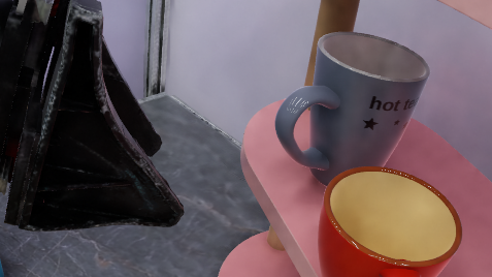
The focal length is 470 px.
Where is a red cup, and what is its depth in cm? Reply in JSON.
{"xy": [398, 220], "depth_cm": 22.4}
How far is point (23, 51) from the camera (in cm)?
16.8
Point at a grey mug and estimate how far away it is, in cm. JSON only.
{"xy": [375, 82], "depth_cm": 23.8}
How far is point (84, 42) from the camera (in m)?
0.17
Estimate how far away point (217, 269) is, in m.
0.47
